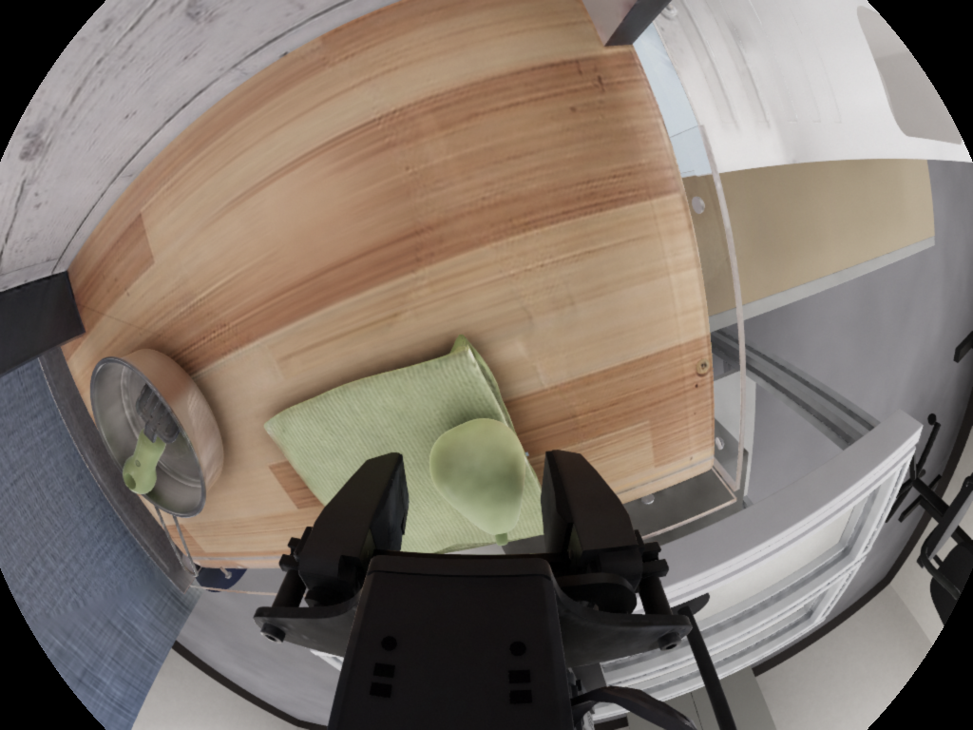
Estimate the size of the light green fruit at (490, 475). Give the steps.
Physical size ≈ 3.6 cm
Endpoints: (442, 434), (521, 501)
Apparent size = √((521 - 442)² + (501 - 434)²) = 104 px
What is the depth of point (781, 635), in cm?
32.5
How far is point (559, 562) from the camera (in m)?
0.079
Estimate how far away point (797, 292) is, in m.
0.204
